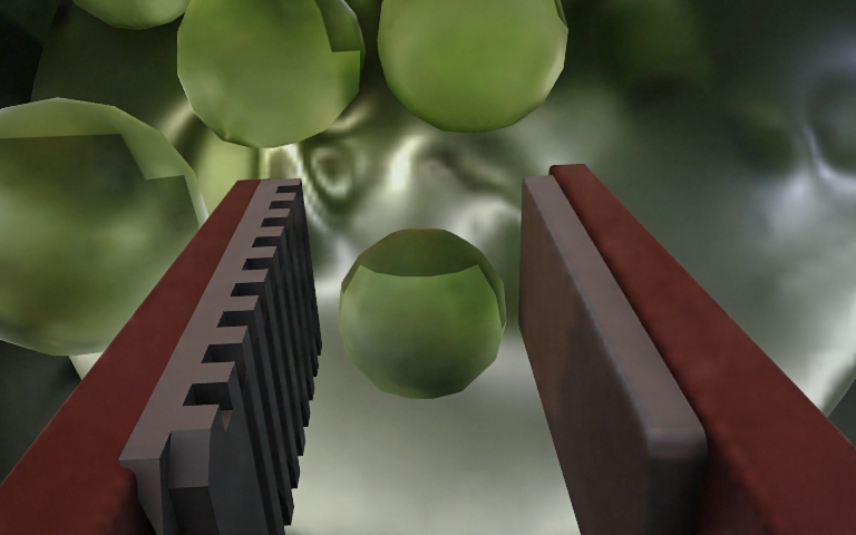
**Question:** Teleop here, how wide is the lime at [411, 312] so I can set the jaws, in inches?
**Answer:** Around 0.8 inches, I'd say.

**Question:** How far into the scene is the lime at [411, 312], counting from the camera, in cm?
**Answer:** About 7.6 centimeters from the camera.

